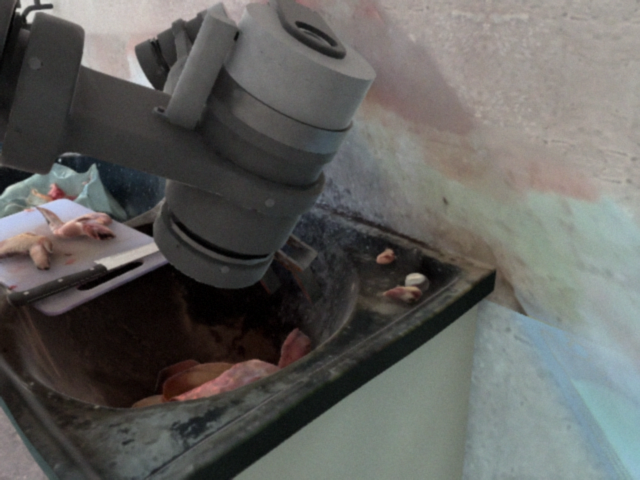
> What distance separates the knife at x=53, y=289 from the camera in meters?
0.737 m
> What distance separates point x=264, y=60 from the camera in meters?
0.270 m
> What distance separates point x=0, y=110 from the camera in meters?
0.249 m
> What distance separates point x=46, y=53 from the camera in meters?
0.245 m
